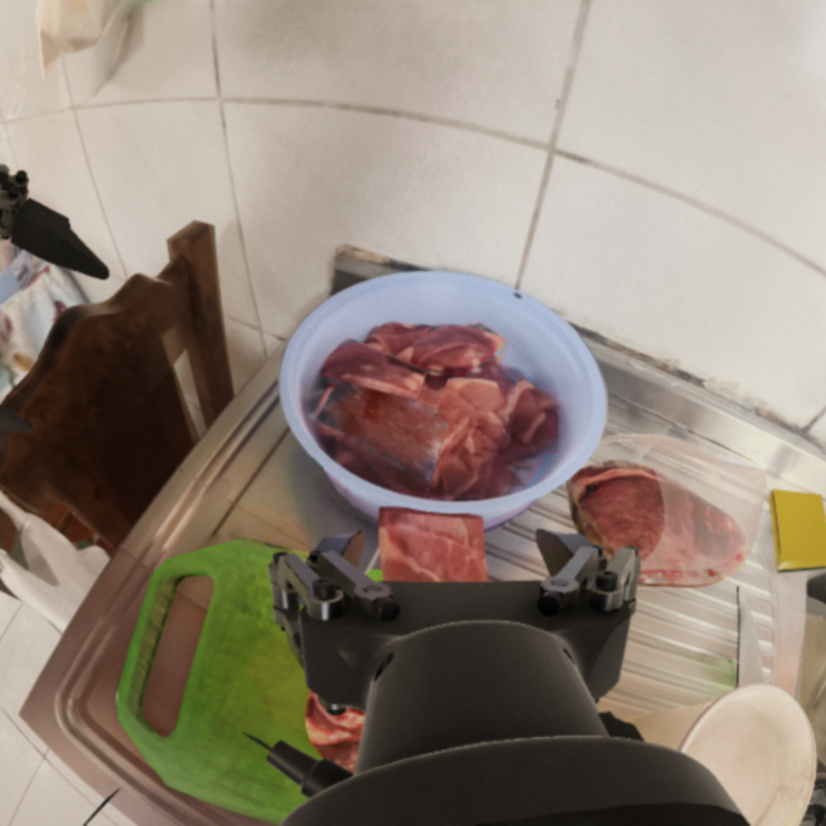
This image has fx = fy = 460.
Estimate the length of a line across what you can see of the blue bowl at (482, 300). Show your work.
True size: about 23.9 cm
Edge pixels: (278, 373), (606, 413)
Size in the image = sqrt((606 - 278)^2 + (413 - 373)^2) = 330 px
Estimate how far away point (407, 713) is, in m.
0.063
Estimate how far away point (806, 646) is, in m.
0.343
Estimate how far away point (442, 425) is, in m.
0.377
